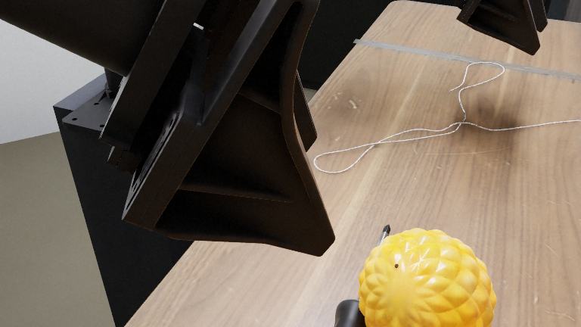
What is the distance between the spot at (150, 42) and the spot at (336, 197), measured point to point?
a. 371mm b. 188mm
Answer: a. 371mm
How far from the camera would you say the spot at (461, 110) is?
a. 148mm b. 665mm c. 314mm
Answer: b. 665mm
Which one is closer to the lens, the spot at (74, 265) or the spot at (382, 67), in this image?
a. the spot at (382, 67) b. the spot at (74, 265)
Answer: a. the spot at (382, 67)
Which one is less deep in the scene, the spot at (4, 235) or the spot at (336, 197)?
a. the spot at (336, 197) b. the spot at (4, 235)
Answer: a. the spot at (336, 197)
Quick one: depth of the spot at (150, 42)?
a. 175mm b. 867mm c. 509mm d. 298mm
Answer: a. 175mm
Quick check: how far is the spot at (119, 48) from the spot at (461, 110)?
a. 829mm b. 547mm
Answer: b. 547mm
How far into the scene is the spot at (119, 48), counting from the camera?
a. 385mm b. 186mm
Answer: b. 186mm
